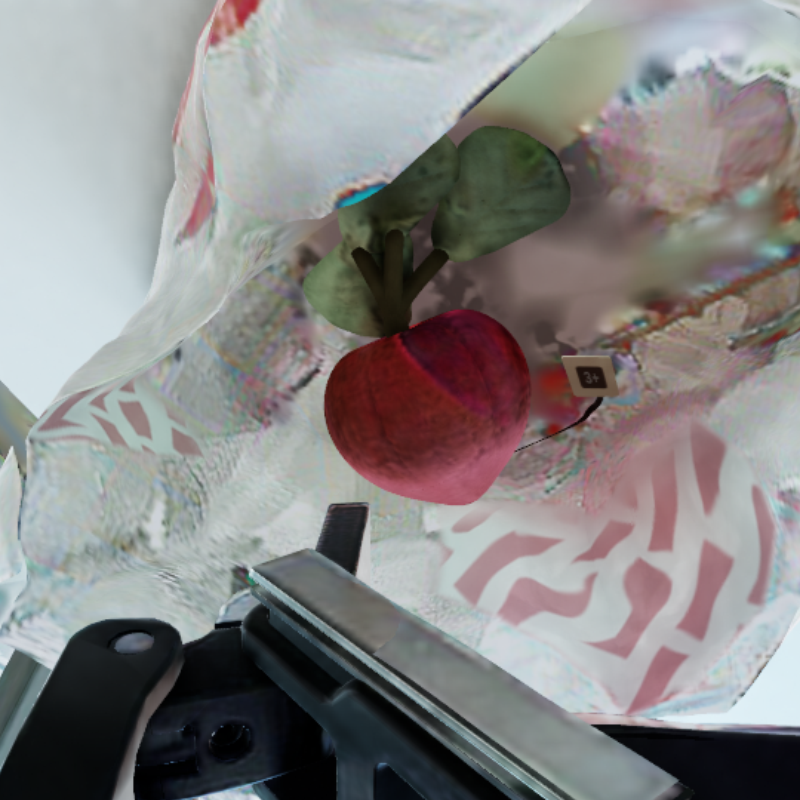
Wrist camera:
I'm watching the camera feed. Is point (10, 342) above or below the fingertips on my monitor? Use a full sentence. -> In the picture, point (10, 342) is above the fingertips.
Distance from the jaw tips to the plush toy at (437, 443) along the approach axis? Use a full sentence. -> For the fingertips to be even with the plush toy at (437, 443), the arm must advance 11.6 cm.
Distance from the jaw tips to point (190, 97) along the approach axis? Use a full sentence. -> For the fingertips to be even with point (190, 97), the arm must advance 14.1 cm.
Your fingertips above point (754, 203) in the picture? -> No.
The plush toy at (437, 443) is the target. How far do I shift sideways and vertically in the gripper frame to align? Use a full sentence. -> The sideways and vertical offset from the gripper's axis to the plush toy at (437, 443) is 3.1 cm left and 2.4 cm down.
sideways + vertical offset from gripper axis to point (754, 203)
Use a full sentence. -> The in-plane displacement from the gripper axis to point (754, 203) amounts to 8.2 cm right and 5.2 cm up.
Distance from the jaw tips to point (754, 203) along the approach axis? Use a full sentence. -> For the fingertips to be even with point (754, 203), the arm must advance 15.3 cm.
